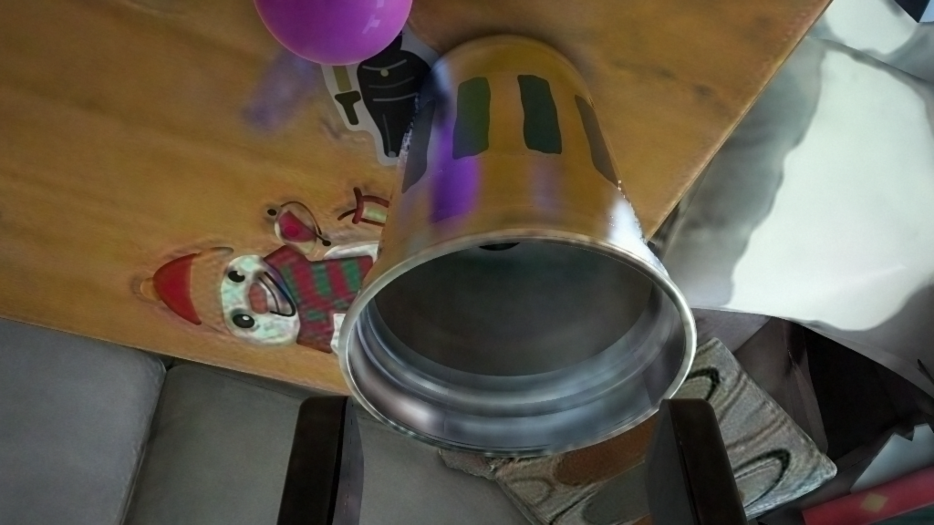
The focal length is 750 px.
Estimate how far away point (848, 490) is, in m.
1.304
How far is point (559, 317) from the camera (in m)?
0.261
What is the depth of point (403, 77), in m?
0.279
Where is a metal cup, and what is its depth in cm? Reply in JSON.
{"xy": [503, 159], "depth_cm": 20.2}
